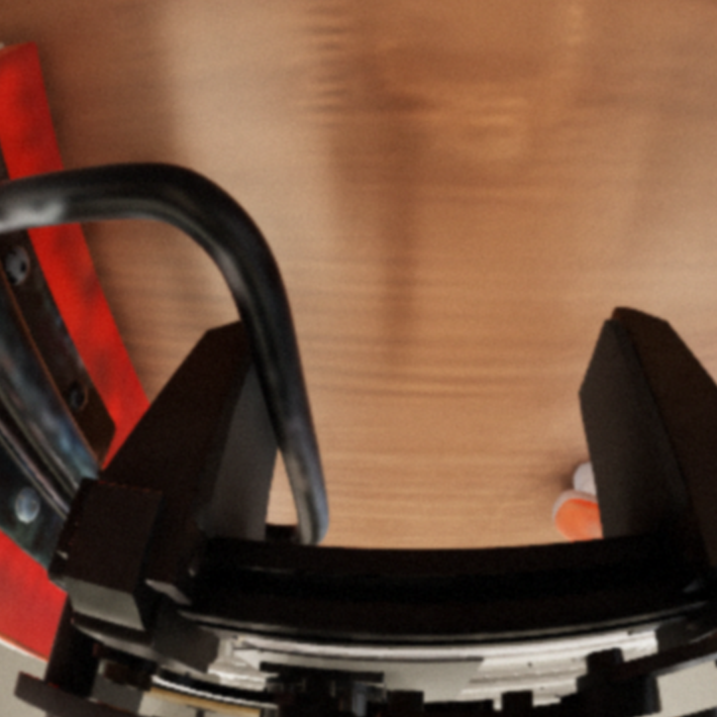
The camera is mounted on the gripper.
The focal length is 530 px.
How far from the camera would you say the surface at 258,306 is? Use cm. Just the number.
6.6
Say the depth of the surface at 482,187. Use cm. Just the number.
9.7
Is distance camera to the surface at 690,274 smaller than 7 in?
Yep.
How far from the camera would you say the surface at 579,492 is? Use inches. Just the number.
6.2
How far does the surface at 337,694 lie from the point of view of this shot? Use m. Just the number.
0.316
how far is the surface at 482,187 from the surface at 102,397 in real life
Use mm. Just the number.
109
